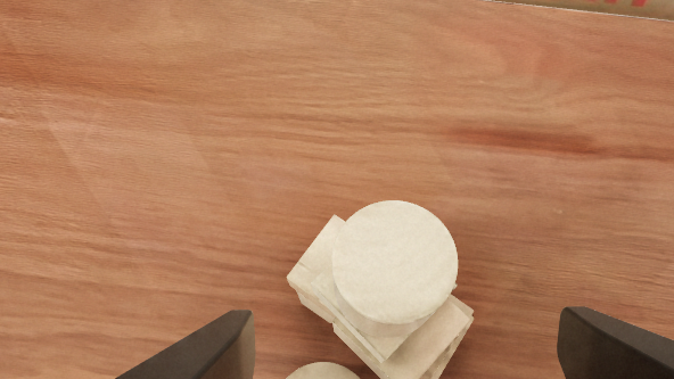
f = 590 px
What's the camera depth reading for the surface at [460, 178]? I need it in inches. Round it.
10 inches
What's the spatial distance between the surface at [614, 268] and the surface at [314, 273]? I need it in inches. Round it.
5 inches
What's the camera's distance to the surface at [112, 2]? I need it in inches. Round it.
12 inches
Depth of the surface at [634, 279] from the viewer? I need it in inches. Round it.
10 inches
